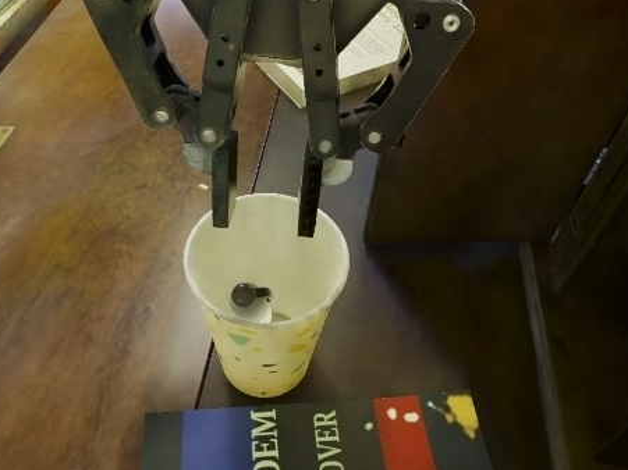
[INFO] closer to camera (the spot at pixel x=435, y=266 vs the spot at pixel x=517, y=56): The spot at pixel x=517, y=56.
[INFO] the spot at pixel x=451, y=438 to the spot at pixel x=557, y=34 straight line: 236mm.
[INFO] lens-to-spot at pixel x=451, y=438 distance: 341mm.
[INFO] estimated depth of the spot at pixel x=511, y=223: 454mm.
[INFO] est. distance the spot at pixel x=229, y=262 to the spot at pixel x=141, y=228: 145mm.
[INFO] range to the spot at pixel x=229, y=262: 363mm.
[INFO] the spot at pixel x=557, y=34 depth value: 328mm.
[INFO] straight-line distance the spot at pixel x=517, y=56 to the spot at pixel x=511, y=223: 154mm.
